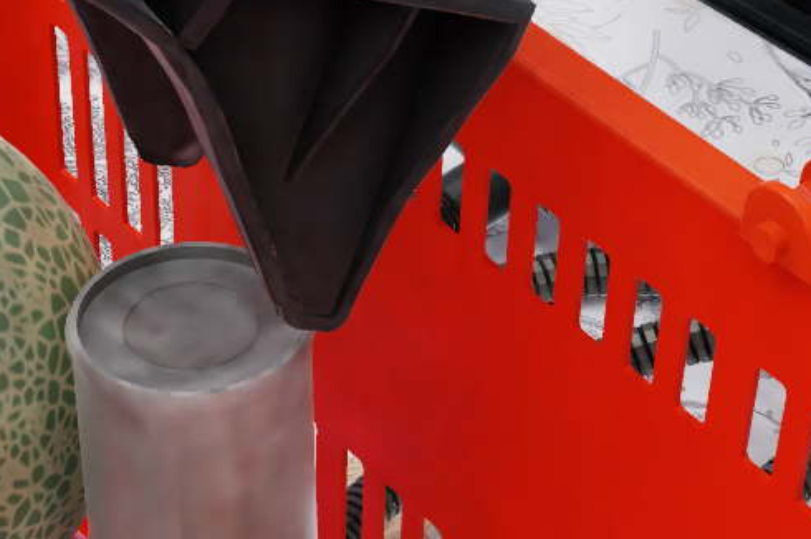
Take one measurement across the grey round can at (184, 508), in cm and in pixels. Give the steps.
Real size ≈ 4.9 cm
Opposite edges: (88, 519), (315, 495)
Apparent size = √((315 - 88)² + (519 - 495)²) = 228 px
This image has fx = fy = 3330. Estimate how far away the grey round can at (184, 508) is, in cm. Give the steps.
Distance = focal length × real size / apparent size = 3330 × 4.9 / 228 = 71.6 cm
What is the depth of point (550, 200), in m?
0.650
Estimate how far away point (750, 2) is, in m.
1.080
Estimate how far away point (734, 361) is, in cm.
61.6
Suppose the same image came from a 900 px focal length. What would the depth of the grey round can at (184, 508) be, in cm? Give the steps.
Distance = focal length × real size / apparent size = 900 × 4.9 / 228 = 19.3 cm
